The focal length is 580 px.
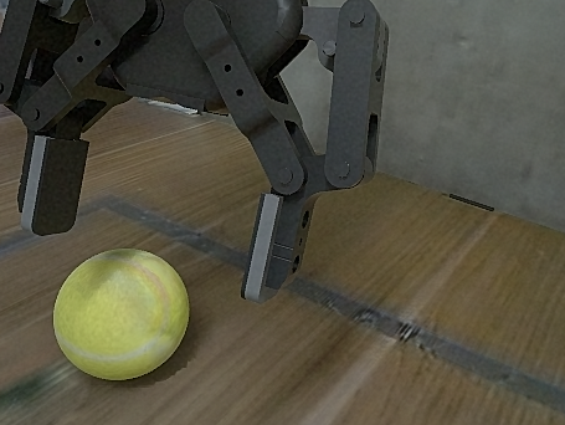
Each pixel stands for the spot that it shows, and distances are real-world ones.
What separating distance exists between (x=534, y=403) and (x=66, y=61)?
0.939 ft

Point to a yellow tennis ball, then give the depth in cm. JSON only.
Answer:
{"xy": [106, 300], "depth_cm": 27.9}

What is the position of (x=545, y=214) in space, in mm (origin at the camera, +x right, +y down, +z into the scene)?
(236, 2, 502)

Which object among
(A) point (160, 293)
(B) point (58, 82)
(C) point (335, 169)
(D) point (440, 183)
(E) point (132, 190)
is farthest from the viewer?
(D) point (440, 183)

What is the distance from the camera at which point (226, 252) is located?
0.433 meters

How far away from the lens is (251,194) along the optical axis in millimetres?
525

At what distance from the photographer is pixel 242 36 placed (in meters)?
0.189

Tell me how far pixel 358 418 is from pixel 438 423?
42mm

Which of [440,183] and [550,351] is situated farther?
[440,183]

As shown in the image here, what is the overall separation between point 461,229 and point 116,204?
0.960ft

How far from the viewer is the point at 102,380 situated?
314mm

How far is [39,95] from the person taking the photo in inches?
8.55

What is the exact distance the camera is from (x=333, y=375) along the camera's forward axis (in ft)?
1.065

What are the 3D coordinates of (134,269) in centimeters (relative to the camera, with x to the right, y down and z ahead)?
(-7.2, 2.7, 29.0)

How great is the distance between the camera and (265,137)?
18.8cm

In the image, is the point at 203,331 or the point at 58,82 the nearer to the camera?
the point at 58,82

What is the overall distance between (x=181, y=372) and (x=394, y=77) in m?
0.354

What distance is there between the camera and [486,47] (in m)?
0.487
